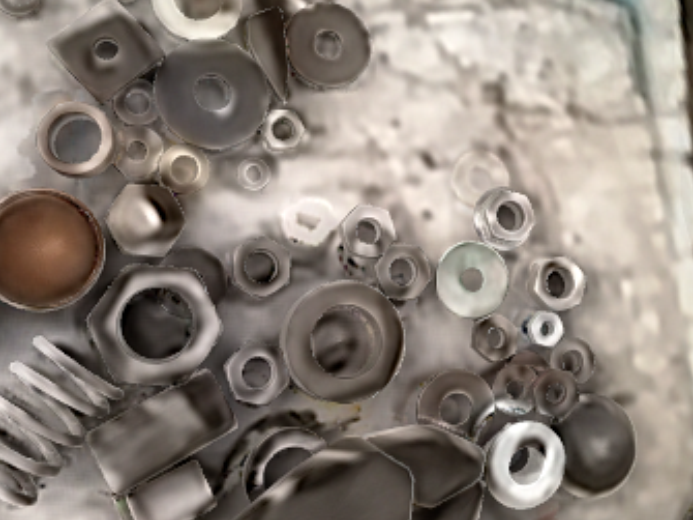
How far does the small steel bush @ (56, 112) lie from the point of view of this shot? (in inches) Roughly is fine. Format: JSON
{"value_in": 8}
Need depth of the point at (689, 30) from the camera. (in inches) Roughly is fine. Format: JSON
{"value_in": 9}
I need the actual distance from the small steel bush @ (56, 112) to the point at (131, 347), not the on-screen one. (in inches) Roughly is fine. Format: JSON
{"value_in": 2}
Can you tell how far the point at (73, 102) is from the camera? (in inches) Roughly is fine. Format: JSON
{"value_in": 8}
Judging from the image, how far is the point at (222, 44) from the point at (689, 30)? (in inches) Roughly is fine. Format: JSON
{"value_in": 5}
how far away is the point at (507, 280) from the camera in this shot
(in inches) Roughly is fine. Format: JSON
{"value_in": 8}
